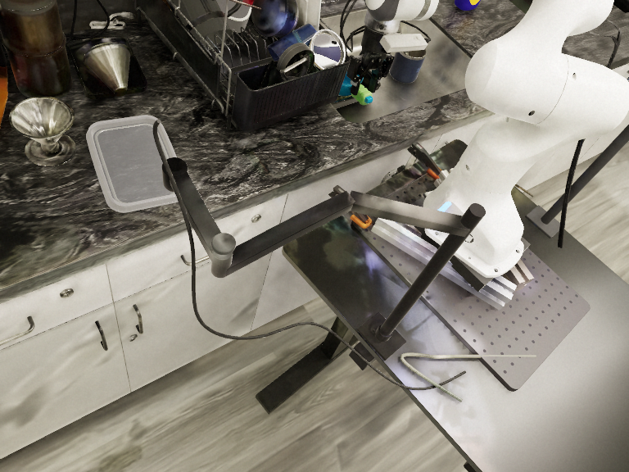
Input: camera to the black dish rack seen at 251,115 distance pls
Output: Roughly 1.046 m.
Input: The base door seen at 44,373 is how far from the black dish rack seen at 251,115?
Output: Roughly 0.716 m.
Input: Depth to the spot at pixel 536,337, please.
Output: Roughly 1.041 m.
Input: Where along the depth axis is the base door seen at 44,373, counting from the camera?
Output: Roughly 1.147 m.
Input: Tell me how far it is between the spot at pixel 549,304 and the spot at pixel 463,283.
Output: Roughly 0.199 m.
